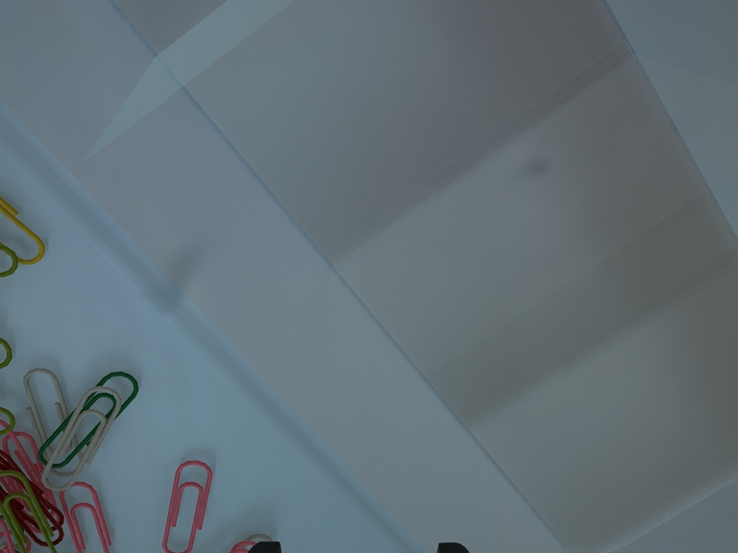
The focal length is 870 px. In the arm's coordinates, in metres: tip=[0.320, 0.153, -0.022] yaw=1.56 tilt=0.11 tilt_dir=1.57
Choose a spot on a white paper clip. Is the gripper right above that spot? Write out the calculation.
White paper clip: pixel (64, 487)
Where the gripper would land: (345, 482)
Error right in the image ≈ -0.057 m
Error up in the image ≈ -0.043 m
Image right, in the arm's axes = (cos(yaw), sin(yaw)) = (cos(1.56), sin(1.56)) = (0.011, 1.000)
Image up, in the arm's axes = (-sin(yaw), cos(yaw)) = (-1.000, 0.011)
Move = error right × image right + error up × image up = -0.057 × (0.011, 1.000) + (-0.043) × (-1.000, 0.011) = (0.042, -0.057) m
Goal = tip + move = (0.320, 0.153) + (0.042, -0.057) = (0.362, 0.096) m
Distance to move = √(0.042² + (-0.057)²) = 0.071 m
Lined up (within 0.02 m)? 0.071 ≥ 0.02, so no
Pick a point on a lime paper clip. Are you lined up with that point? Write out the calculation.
Lime paper clip: pixel (30, 493)
Where the gripper would land: (345, 482)
Error right in the image ≈ -0.064 m
Error up in the image ≈ -0.041 m
Image right, in the arm's axes = (cos(yaw), sin(yaw)) = (cos(1.56), sin(1.56)) = (0.011, 1.000)
Image up, in the arm's axes = (-sin(yaw), cos(yaw)) = (-1.000, 0.011)
Move = error right × image right + error up × image up = -0.064 × (0.011, 1.000) + (-0.041) × (-1.000, 0.011) = (0.040, -0.064) m
Goal = tip + move = (0.320, 0.153) + (0.040, -0.064) = (0.360, 0.089) m
Distance to move = √(0.040² + (-0.064)²) = 0.075 m
Lined up (within 0.02 m)? 0.075 ≥ 0.02, so no
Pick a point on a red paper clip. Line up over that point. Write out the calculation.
Red paper clip: pixel (57, 524)
Where the gripper would land: (345, 482)
Error right in the image ≈ -0.059 m
Error up in the image ≈ -0.051 m
Image right, in the arm's axes = (cos(yaw), sin(yaw)) = (cos(1.56), sin(1.56)) = (0.011, 1.000)
Image up, in the arm's axes = (-sin(yaw), cos(yaw)) = (-1.000, 0.011)
Move = error right × image right + error up × image up = -0.059 × (0.011, 1.000) + (-0.051) × (-1.000, 0.011) = (0.050, -0.060) m
Goal = tip + move = (0.320, 0.153) + (0.050, -0.060) = (0.370, 0.093) m
Distance to move = √(0.050² + (-0.060)²) = 0.078 m
Lined up before the move (within 0.02 m)? 0.078 ≥ 0.02, so no
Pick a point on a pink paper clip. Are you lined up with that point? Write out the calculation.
Pink paper clip: pixel (25, 465)
Where the gripper would land: (345, 482)
Error right in the image ≈ -0.065 m
Error up in the image ≈ -0.038 m
Image right, in the arm's axes = (cos(yaw), sin(yaw)) = (cos(1.56), sin(1.56)) = (0.011, 1.000)
Image up, in the arm's axes = (-sin(yaw), cos(yaw)) = (-1.000, 0.011)
Move = error right × image right + error up × image up = -0.065 × (0.011, 1.000) + (-0.038) × (-1.000, 0.011) = (0.037, -0.065) m
Goal = tip + move = (0.320, 0.153) + (0.037, -0.065) = (0.357, 0.088) m
Distance to move = √(0.037² + (-0.065)²) = 0.075 m
Lined up (within 0.02 m)? 0.075 ≥ 0.02, so no
